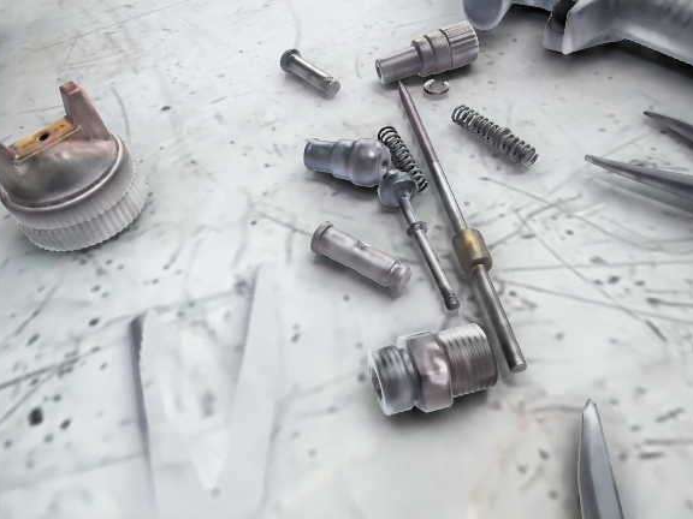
Question: What's the camera's distance to the dark valve plug at (368, 166)? (Unit: cm) Leave out the unit.
Answer: 14.2

Question: I want to know how far the surface at (362, 455) is from the camera. (Unit: cm) Leave out the unit.
Answer: 10.4

Question: From the camera's point of view, which is nearer: the small grey spring at (509, 143) or the long fluid needle at (471, 251)?
Answer: long fluid needle

Question: For this photo, is the small silver threaded fitting at (442, 377) or the short silver pin at (345, 250) closer to the camera?
Answer: small silver threaded fitting

